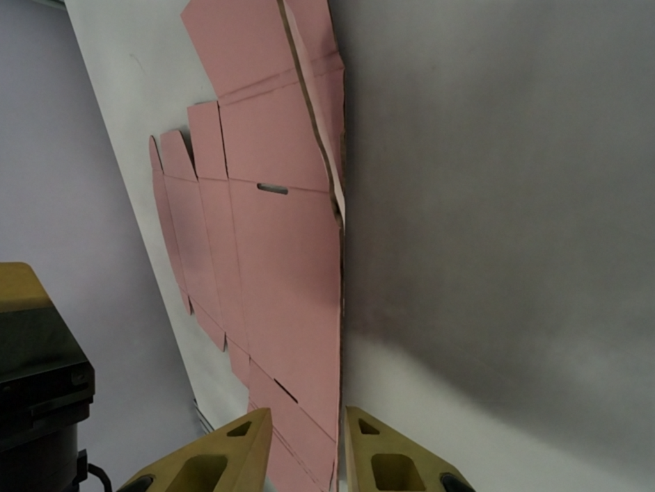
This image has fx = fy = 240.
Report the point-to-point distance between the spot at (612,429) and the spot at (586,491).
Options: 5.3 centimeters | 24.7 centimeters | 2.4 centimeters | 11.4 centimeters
2.4 centimeters
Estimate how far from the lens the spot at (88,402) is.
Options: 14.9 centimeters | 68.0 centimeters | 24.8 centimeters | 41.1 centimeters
14.9 centimeters
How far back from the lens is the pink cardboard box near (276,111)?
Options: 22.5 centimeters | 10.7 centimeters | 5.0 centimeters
10.7 centimeters
